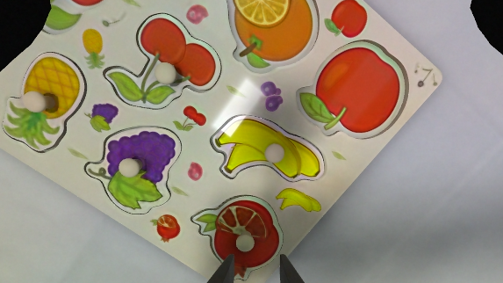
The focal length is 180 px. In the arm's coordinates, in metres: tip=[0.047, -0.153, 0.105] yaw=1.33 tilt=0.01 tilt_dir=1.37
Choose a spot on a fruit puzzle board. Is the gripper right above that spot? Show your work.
Fruit puzzle board: at (358, 84)
Going straight down, the gripper lands at: (257, 232)
Offset right in the image ≈ 0.069 m
Offset up in the image ≈ 0.108 m
Image right, in the arm's axes = (cos(yaw), sin(yaw)) = (cos(1.33), sin(1.33)) = (0.238, 0.971)
Image up, in the arm's axes = (-sin(yaw), cos(yaw)) = (-0.971, 0.238)
Move = offset right * image right + offset up * image up = 0.069 * (0.238, 0.971) + 0.108 * (-0.971, 0.238) = (-0.088, 0.093) m
Goal = tip + move = (0.047, -0.153) + (-0.088, 0.093) = (-0.041, -0.060) m
Distance to move = sqrt((-0.088)^2 + 0.093^2) = 0.128 m
Lined up (within 0.02 m)? 0.128 >= 0.02, so no
